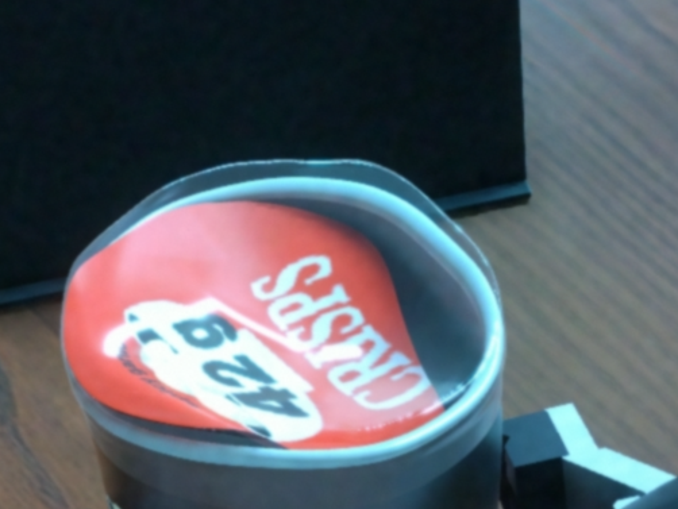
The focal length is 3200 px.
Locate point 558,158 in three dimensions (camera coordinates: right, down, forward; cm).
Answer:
(4.7, -2.1, 68.9)

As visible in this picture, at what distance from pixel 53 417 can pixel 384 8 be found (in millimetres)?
106

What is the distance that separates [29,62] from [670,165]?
14.4cm

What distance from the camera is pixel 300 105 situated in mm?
653

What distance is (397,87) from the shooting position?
65.6 centimetres

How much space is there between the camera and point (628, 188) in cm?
68.0

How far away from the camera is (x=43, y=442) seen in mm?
635

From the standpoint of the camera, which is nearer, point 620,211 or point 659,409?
point 659,409

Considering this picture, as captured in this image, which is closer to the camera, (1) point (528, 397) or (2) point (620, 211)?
(1) point (528, 397)

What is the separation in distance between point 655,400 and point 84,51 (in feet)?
0.434

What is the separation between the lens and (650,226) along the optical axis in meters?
0.671

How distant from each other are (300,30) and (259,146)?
0.029 m

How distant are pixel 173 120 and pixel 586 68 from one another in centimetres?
11.1

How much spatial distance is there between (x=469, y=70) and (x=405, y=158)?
0.024 m

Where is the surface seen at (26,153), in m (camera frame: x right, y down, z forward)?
(-0.063, -0.020, 0.645)

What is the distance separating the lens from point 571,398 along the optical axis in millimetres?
633

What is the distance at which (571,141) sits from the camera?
694 mm

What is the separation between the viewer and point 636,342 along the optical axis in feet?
2.113

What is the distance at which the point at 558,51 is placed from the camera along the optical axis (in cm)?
71.8

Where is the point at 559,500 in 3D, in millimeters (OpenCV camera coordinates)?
(37, 41, 536)
